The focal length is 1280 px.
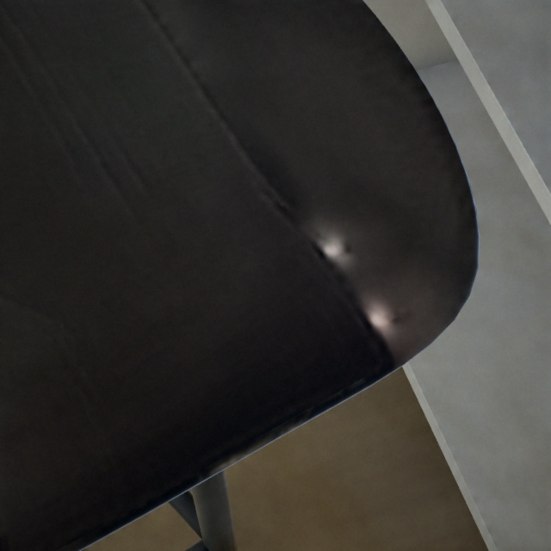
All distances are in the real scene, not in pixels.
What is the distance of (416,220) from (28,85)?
0.16m

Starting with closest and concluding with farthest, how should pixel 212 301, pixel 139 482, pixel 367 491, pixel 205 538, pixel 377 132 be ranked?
pixel 139 482
pixel 212 301
pixel 377 132
pixel 205 538
pixel 367 491

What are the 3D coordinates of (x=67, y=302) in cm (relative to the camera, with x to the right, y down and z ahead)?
(-7.4, 1.0, 45.4)

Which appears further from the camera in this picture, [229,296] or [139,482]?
[229,296]

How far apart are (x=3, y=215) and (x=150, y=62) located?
0.289ft

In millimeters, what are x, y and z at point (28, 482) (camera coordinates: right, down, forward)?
(-82, 68, 425)

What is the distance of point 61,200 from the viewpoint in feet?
1.56

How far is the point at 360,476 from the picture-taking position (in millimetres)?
1141

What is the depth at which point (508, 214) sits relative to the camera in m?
1.16

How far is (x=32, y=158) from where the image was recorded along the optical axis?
1.581 feet

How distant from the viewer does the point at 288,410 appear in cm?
44.7

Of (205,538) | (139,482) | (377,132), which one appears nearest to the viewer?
(139,482)

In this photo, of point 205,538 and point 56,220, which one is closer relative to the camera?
point 56,220

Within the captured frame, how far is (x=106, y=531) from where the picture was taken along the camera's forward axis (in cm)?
42.8

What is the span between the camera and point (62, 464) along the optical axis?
1.406 ft

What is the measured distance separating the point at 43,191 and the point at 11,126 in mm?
32

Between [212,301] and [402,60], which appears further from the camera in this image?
[402,60]

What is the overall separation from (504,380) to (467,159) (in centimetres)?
22.4

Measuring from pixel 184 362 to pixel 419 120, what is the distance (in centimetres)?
14.2

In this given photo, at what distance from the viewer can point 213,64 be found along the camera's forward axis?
0.51 meters

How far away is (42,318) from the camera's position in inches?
17.75

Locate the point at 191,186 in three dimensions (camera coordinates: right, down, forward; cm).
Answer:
(-3.1, -3.3, 48.1)

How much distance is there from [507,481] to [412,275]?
59.7 cm
